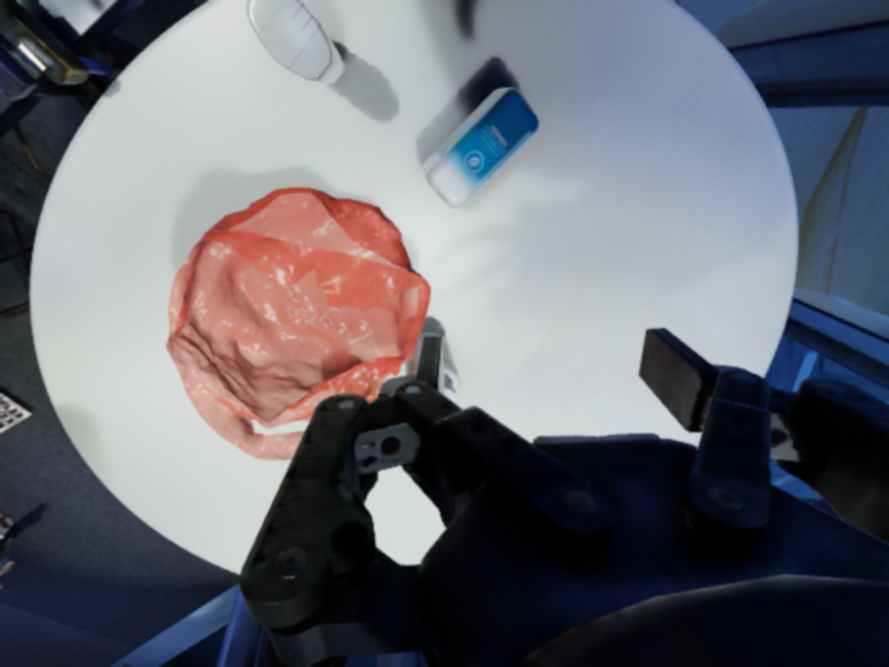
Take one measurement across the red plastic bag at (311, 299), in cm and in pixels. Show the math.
True size ≈ 22.9 cm
Opposite edges: (184, 390), (401, 235)
Apparent size = √((401 - 184)² + (390 - 235)²) = 267 px
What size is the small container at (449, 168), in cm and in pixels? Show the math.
True size ≈ 9.6 cm
Opposite edges: (435, 191), (526, 100)
Apparent size = √((526 - 435)² + (191 - 100)²) = 129 px
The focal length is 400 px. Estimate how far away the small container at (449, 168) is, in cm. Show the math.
Depth = focal length × true size / apparent size = 400 × 9.6 / 129 = 29.8 cm
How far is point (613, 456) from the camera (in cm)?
9.0
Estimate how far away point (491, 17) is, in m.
0.325
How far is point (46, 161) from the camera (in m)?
1.191
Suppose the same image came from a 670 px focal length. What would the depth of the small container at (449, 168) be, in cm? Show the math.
Depth = focal length × true size / apparent size = 670 × 9.6 / 129 = 49.9 cm
